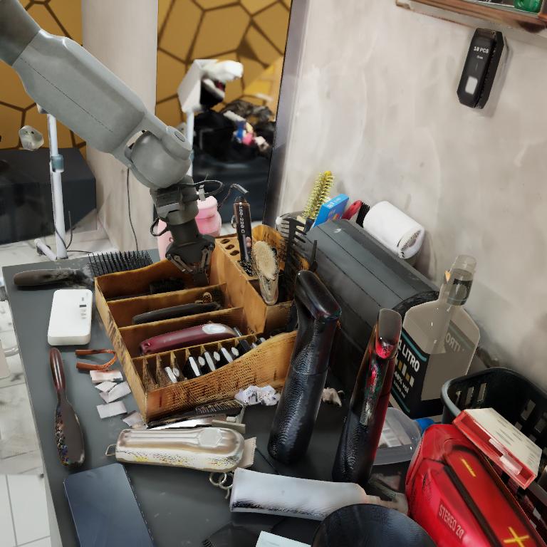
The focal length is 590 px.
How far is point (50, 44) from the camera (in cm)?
82.2
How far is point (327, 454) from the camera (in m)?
0.843
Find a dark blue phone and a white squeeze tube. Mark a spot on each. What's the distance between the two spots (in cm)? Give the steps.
Dark blue phone: at (117, 516), depth ≈ 70.5 cm
White squeeze tube: at (321, 494), depth ≈ 72.1 cm
Gap in the image plane ≈ 24.7 cm
Depth gap = 72.1 − 70.5 = 1.6 cm
Straight-line distance = √(gap in the image plane² + depth gap²) = √(24.7² + 1.6²) = 24.8 cm
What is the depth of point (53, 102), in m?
0.855
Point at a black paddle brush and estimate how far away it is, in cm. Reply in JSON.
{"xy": [85, 273], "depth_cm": 113.5}
